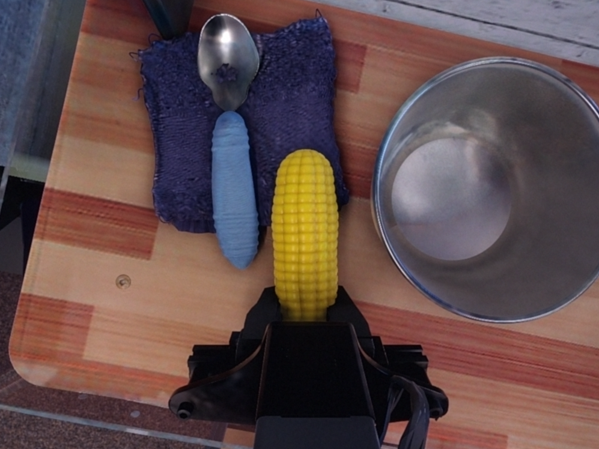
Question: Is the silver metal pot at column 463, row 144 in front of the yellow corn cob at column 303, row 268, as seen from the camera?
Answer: nope

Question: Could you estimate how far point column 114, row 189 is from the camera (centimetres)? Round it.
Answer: about 19 centimetres

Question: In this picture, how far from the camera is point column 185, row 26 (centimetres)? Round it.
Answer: about 19 centimetres

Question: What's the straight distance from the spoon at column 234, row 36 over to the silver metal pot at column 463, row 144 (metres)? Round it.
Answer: about 0.14 metres

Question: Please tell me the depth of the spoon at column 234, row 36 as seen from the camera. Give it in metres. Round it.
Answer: about 0.18 metres

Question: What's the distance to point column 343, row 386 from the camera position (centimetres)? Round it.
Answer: about 9 centimetres

